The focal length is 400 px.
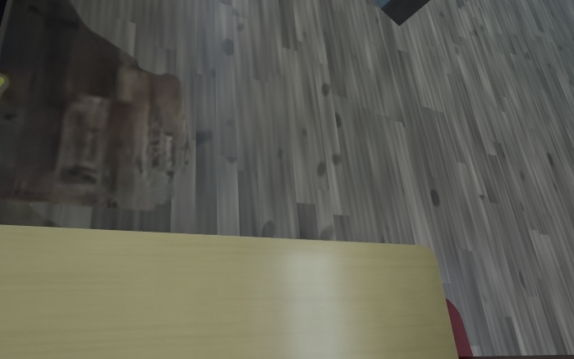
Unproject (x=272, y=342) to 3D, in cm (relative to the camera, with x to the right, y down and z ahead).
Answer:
(-1.2, 12.6, 30.9)

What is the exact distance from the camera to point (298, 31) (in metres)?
1.58

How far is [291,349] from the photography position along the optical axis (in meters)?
0.31

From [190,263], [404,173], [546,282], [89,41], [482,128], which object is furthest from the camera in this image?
[482,128]

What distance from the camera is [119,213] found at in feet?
3.36

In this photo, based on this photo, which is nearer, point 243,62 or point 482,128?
point 243,62

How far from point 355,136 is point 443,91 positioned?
2.059 feet

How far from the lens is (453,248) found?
1.49 m

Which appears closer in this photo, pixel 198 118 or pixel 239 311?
pixel 239 311

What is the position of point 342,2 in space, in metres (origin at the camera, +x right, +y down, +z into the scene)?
(0.242, -0.782, 1.781)

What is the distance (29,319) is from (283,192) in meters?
1.03

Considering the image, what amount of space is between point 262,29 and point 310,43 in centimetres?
20.7

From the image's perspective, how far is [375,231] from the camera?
136.6 cm

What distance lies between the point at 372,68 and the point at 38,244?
1.60 m

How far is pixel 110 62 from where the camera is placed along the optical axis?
1176mm

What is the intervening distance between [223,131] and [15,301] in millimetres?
1034

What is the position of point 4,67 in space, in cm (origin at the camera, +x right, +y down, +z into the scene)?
(-74.1, -29.2, 103.8)

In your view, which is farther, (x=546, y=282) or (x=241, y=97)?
(x=546, y=282)

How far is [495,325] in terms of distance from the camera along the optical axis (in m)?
1.44

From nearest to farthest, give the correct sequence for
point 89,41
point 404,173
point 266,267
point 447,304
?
point 266,267, point 447,304, point 89,41, point 404,173

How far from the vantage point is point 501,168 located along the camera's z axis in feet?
5.95

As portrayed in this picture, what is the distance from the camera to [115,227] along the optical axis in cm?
100.6

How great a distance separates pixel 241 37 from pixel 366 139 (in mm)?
590
